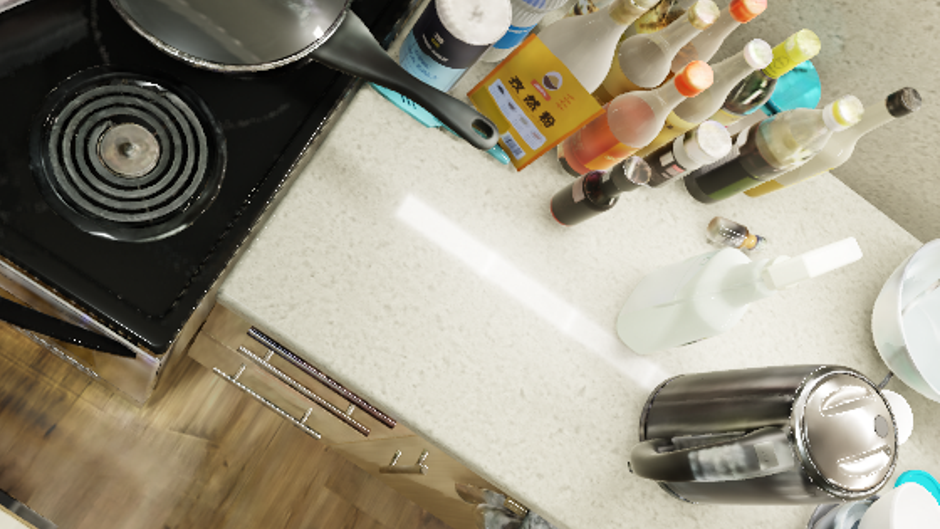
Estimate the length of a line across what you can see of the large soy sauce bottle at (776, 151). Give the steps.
Real size ≈ 6.6 cm
Edge pixels: (761, 120), (787, 172)
Size in pixels = sqrt((787 - 761)^2 + (172 - 120)^2) = 58 px
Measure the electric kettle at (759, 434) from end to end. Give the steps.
Real size ≈ 26.0 cm
Edge pixels: (646, 434), (909, 434)
Size in pixels = 909 - 646 = 263 px
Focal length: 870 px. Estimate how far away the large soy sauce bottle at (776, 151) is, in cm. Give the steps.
Distance = focal length * real size / size in pixels = 870 * 6.6 / 58 = 99.0 cm
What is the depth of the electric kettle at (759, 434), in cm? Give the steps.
Distance = focal length * real size / size in pixels = 870 * 26.0 / 263 = 86.0 cm
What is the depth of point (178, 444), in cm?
166.6
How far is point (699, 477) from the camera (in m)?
0.822
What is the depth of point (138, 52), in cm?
89.5
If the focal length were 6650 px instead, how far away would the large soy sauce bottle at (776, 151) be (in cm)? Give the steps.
Distance = focal length * real size / size in pixels = 6650 * 6.6 / 58 = 756.7 cm
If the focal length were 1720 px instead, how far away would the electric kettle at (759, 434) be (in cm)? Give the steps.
Distance = focal length * real size / size in pixels = 1720 * 26.0 / 263 = 170.0 cm
